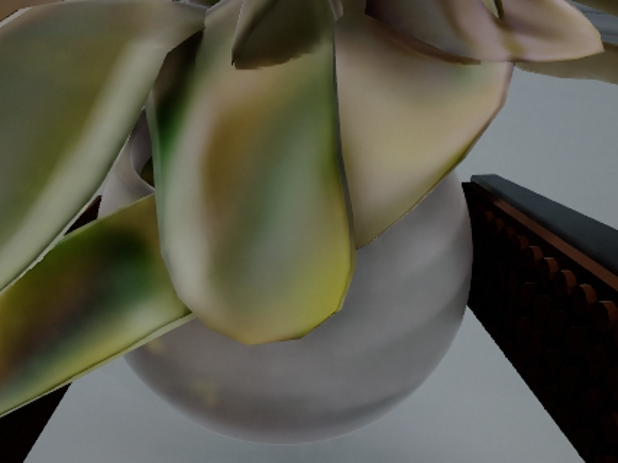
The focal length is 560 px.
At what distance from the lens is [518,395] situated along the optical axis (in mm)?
284

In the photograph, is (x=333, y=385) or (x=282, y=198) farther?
(x=333, y=385)

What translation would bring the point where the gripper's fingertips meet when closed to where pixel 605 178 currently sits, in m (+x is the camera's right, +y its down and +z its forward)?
(0.241, -0.042, 0.347)

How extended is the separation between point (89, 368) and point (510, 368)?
292 mm

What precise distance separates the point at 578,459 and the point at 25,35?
28.1 cm

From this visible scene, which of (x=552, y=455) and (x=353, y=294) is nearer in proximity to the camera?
(x=353, y=294)

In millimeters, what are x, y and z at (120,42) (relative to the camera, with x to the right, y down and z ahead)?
(-15, -15, 44)

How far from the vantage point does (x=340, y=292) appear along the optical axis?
0.114 feet

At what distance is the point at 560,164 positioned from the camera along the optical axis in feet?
1.542

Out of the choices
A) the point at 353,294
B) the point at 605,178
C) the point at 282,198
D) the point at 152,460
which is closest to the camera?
the point at 282,198

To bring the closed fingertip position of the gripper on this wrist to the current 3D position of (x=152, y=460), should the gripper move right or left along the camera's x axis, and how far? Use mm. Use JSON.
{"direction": "left", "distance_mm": 67}

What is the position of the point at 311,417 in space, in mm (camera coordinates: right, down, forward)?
(0, 24, 73)

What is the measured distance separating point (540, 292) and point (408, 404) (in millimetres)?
226

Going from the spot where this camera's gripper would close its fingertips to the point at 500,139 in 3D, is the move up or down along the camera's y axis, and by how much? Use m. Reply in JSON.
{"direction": "up", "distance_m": 0.082}

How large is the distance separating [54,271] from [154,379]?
1.30 inches

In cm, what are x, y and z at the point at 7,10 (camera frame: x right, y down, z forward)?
(-4.1, -3.0, 7.7)

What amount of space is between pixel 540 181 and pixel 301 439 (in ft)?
1.372

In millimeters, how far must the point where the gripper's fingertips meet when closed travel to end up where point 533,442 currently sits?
216

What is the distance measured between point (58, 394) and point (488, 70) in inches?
2.48

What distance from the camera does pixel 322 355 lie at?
67mm

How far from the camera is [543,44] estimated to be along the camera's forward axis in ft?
0.166

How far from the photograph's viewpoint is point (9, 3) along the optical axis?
7.5 centimetres

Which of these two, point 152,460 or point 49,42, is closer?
point 49,42

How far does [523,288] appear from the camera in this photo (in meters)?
0.071

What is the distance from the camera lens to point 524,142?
50.1 cm

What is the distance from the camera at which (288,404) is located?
0.232 feet

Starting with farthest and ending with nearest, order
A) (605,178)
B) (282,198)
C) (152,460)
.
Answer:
(605,178), (152,460), (282,198)
